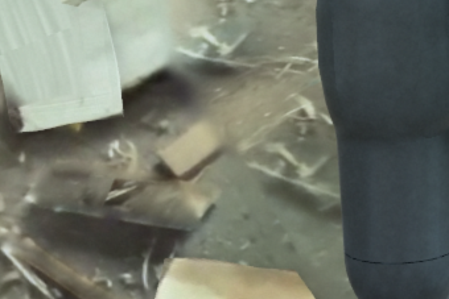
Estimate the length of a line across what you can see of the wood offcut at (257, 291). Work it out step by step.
Physical size ≈ 17.3 cm
Endpoints: (159, 279), (314, 298)
Size in pixels = sqrt((314 - 159)^2 + (298 - 279)^2) = 156 px
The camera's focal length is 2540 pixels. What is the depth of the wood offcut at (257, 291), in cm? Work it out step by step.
Distance from the camera = focal length * physical size / size in pixels = 2540 * 17.3 / 156 = 281.7 cm
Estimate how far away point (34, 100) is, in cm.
286.4
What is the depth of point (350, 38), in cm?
181.5
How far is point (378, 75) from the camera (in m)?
1.819
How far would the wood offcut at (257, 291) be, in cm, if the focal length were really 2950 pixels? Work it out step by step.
Distance from the camera = focal length * physical size / size in pixels = 2950 * 17.3 / 156 = 327.1 cm
